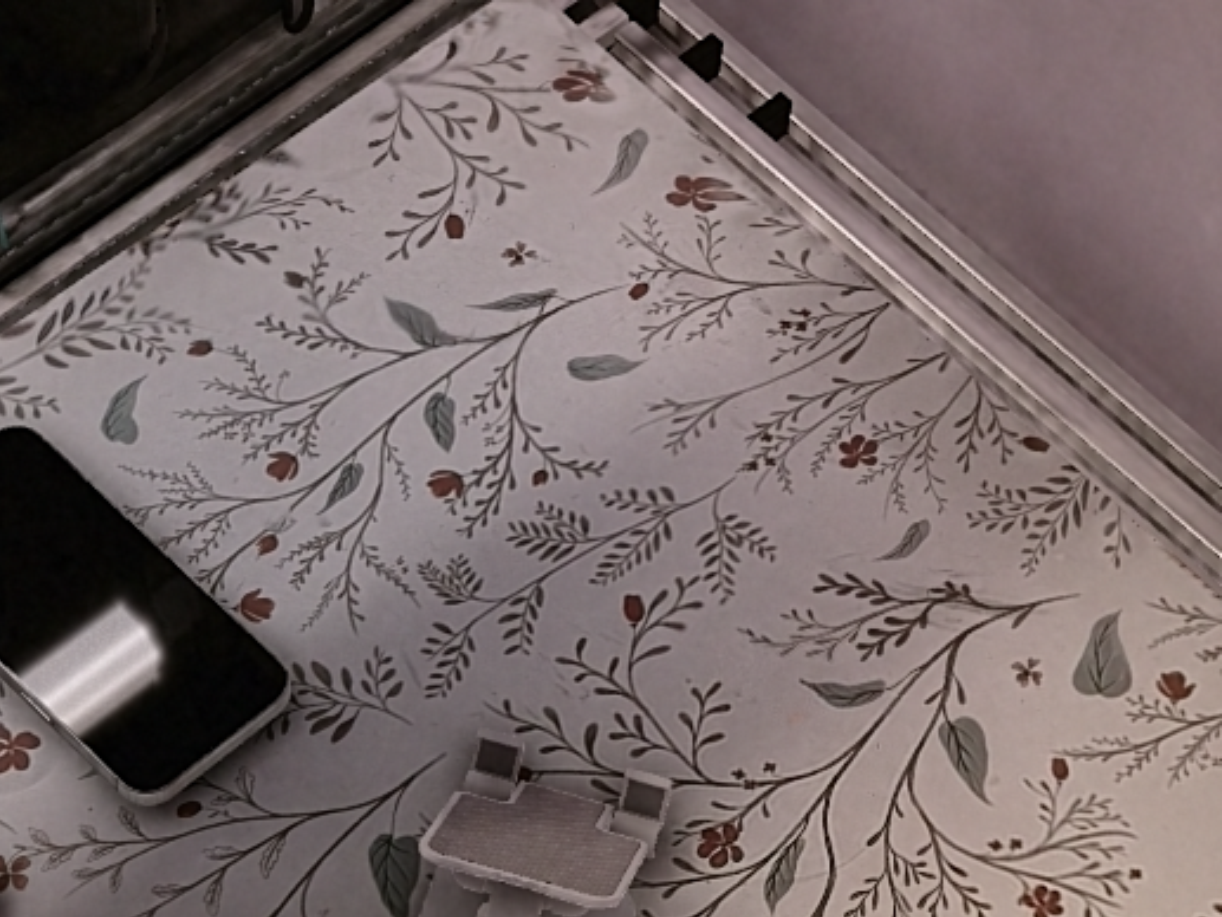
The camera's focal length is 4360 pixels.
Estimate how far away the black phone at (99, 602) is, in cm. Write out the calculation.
Real size ~ 7.2 cm
Edges: (14, 690), (156, 543)
Size in the image = sqrt((156 - 14)**2 + (690 - 543)**2) = 204 px
Depth = focal length * real size / size in the image = 4360 * 7.2 / 204 = 153.9 cm
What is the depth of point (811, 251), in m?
1.559
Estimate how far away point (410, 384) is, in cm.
152.4
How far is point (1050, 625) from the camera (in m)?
1.480
